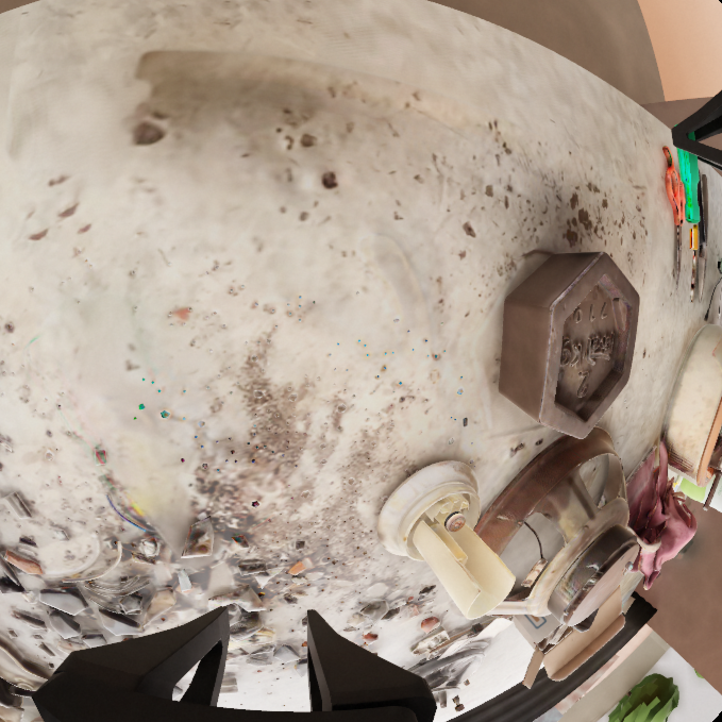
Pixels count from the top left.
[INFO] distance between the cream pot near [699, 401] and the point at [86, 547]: 22 in.
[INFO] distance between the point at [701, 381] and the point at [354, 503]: 16 in.
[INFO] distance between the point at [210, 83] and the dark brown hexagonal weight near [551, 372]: 8 in.
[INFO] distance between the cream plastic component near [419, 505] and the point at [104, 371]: 7 in.
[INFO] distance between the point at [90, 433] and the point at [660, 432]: 22 in.
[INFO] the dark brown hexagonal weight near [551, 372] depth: 7 in.
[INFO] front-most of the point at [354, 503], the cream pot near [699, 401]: The point at [354, 503].
